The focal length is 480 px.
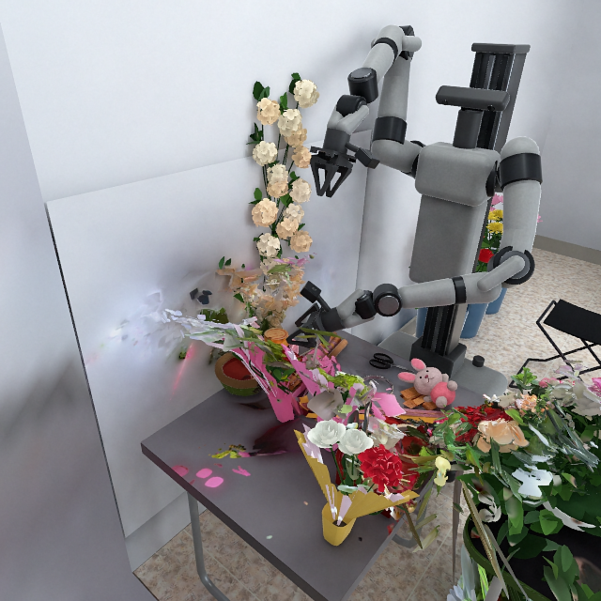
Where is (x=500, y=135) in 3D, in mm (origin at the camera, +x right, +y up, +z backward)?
(549, 452, -1312)

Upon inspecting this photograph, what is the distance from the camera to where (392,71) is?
1248 millimetres

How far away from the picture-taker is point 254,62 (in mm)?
987

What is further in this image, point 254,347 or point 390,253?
point 390,253

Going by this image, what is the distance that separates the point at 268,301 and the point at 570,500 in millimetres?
768

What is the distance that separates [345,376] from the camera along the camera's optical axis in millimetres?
853

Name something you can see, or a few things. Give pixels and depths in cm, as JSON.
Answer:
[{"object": "pink wrapped flower bouquet", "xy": [262, 356], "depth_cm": 93.0}, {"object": "pink plush bunny", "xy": [436, 381], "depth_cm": 109.9}, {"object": "black stool", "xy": [571, 320], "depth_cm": 181.0}, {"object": "peach blossom spray", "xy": [270, 269], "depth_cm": 115.4}, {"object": "yellow wrapped bouquet", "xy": [378, 471], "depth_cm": 67.8}]

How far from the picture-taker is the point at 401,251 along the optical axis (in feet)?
6.144

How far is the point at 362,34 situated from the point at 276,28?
1.075 feet

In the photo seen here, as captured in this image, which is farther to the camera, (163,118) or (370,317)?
(370,317)

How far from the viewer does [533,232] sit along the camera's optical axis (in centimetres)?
106.2

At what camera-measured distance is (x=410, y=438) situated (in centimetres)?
96.2

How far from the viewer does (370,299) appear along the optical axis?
112.1 cm

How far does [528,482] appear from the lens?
0.720m

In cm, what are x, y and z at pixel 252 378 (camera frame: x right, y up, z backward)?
(-11.5, -18.7, -113.9)

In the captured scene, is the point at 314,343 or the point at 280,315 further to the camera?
the point at 280,315

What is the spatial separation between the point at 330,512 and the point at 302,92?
86.9 centimetres

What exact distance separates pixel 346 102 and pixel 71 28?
1.831 feet
